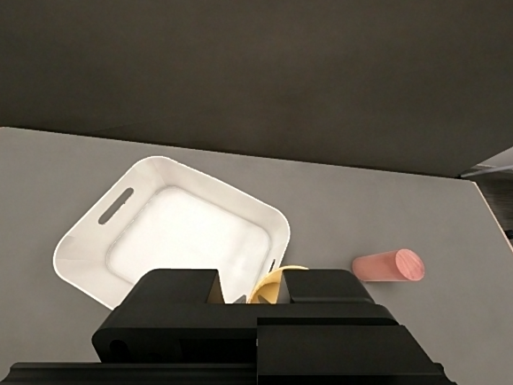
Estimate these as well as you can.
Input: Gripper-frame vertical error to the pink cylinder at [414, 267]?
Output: down: 2.2 inches
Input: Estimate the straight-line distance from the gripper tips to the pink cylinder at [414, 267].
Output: 10.3 inches
